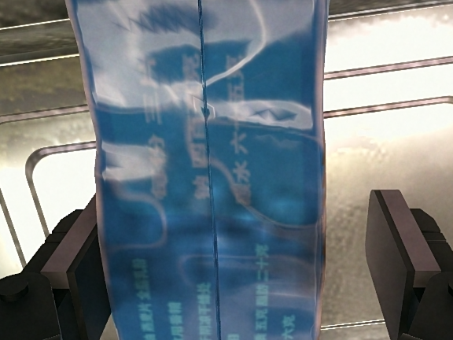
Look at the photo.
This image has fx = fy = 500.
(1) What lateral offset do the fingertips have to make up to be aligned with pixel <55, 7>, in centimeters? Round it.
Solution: left by 5 cm
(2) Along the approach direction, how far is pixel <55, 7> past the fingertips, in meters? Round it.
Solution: 0.02 m
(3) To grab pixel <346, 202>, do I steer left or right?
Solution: right
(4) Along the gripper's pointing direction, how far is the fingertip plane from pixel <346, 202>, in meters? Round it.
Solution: 0.03 m
